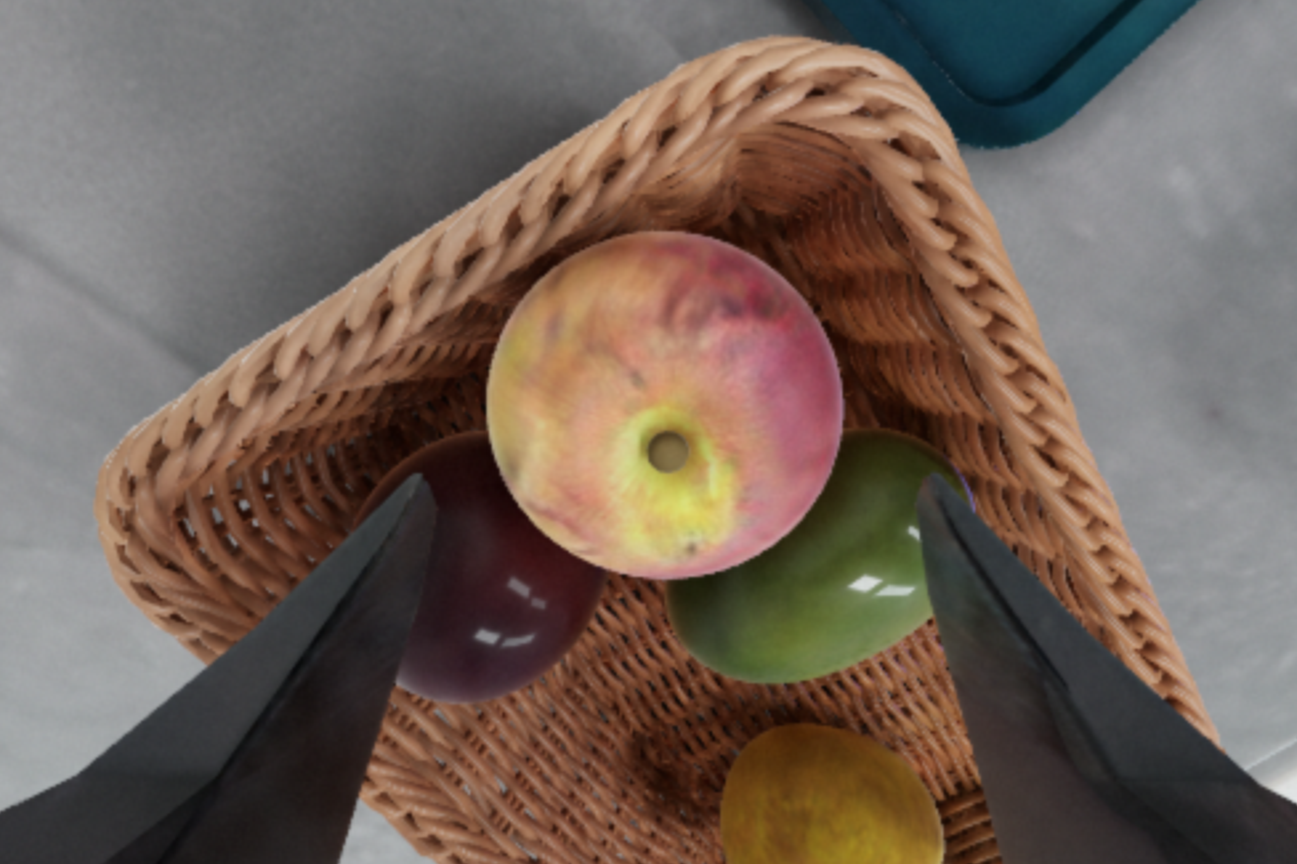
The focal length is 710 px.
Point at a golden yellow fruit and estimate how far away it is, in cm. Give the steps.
Pixel: (833, 793)
Edge pixels: (720, 824), (940, 824)
Size in the image = 940 - 720 = 220 px
Physical size ≈ 6.7 cm
Depth = focal length * physical size / size in the image = 710 * 6.7 / 220 = 21.6 cm
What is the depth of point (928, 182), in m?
0.129
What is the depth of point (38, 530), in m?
0.227
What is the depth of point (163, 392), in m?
0.209
